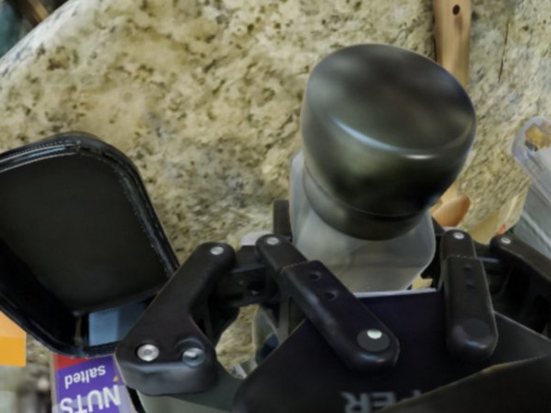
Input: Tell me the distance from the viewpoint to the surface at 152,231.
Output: Approximately 215 mm.
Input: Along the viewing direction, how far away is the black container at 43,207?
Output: 220 mm.
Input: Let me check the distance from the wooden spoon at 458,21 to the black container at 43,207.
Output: That's roughly 326 mm.
